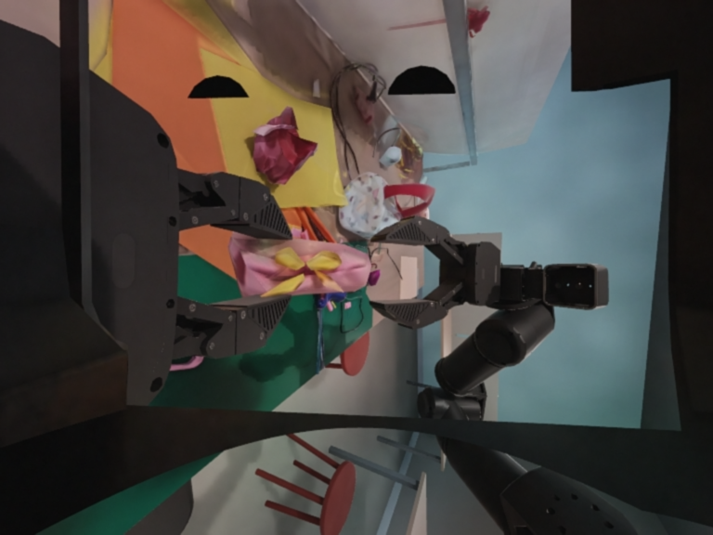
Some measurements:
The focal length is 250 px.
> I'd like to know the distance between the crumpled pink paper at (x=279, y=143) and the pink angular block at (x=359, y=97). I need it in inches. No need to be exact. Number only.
17
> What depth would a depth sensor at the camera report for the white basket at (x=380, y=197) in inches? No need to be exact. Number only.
23
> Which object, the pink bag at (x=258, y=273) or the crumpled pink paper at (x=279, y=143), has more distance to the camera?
crumpled pink paper
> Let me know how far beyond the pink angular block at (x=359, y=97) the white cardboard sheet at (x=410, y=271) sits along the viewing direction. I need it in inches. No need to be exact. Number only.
22
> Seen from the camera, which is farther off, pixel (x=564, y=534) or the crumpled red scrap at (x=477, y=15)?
crumpled red scrap at (x=477, y=15)
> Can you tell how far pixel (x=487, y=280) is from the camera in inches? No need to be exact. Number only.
12
